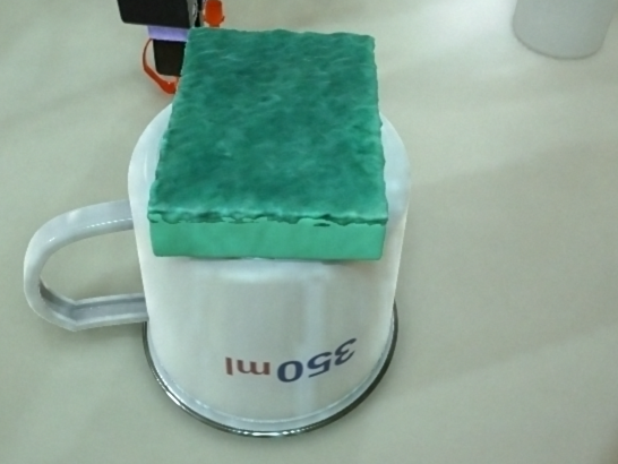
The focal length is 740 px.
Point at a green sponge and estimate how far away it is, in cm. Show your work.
Pixel: (240, 151)
Edges: (160, 141), (382, 145)
Apparent span = √((382 − 160)² + (145 − 141)²) = 222 px
True span ≈ 6.0 cm
Distance from the camera = focal length × true span ÷ apparent span = 740 × 6.0 ÷ 222 = 20.0 cm
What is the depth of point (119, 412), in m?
0.255
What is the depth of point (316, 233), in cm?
18.9
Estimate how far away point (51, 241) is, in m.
0.221
